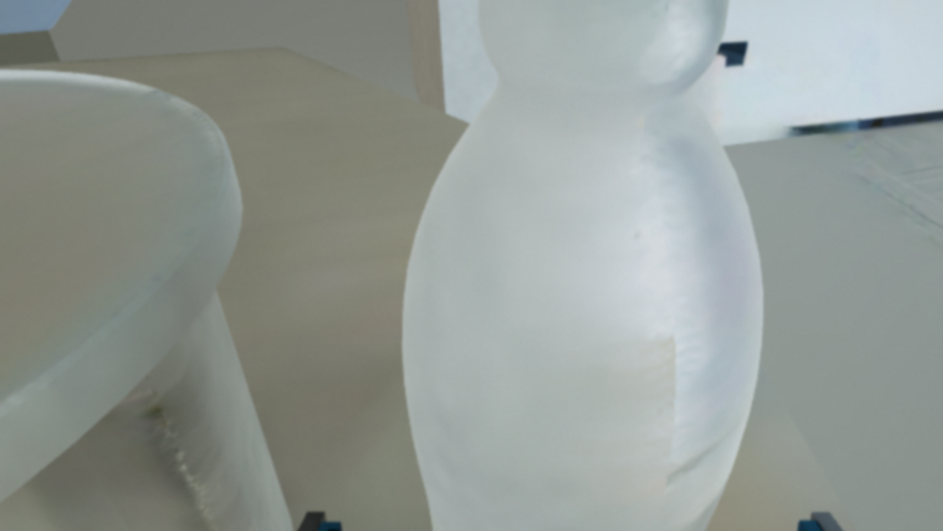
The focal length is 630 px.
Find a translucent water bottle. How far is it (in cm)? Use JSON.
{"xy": [538, 236], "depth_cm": 7.9}
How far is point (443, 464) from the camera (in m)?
0.101
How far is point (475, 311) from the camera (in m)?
0.084
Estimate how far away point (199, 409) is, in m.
0.142
